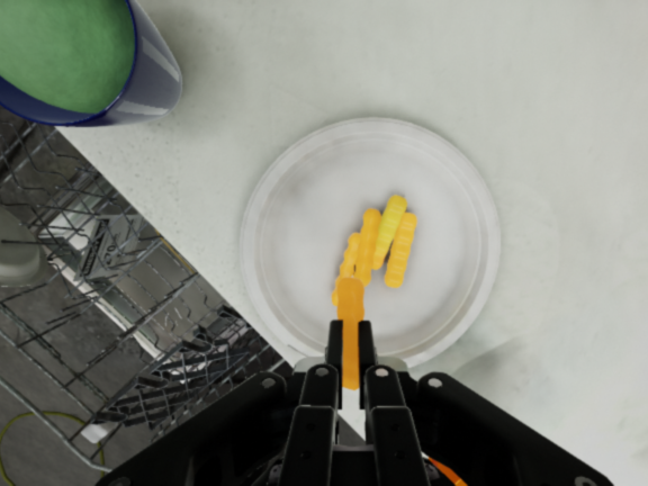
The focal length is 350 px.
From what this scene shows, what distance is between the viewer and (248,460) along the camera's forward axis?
0.12 metres

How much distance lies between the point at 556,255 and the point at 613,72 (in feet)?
0.42

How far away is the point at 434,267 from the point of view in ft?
0.83

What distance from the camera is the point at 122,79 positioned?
16.6 centimetres

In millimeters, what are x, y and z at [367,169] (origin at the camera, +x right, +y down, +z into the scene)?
(30, -51, 241)

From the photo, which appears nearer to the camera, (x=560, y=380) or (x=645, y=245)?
(x=645, y=245)

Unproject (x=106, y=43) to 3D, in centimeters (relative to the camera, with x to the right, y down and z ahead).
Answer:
(-9.1, -8.4, 15.6)

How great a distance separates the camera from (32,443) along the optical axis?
1.32 meters

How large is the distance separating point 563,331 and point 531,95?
0.18 meters

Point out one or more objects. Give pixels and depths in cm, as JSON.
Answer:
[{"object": "toy fry", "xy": [397, 246], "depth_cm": 24.1}]

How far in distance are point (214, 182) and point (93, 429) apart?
0.43 meters

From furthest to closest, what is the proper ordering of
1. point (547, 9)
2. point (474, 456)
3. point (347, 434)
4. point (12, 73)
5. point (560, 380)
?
point (347, 434), point (560, 380), point (547, 9), point (12, 73), point (474, 456)

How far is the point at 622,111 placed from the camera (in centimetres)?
22.9

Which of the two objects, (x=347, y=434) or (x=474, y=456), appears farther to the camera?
(x=347, y=434)

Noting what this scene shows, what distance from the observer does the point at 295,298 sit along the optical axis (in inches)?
10.23

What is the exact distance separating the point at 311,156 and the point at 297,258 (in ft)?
0.24

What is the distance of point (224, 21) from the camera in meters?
0.23

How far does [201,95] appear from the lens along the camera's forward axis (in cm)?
23.9
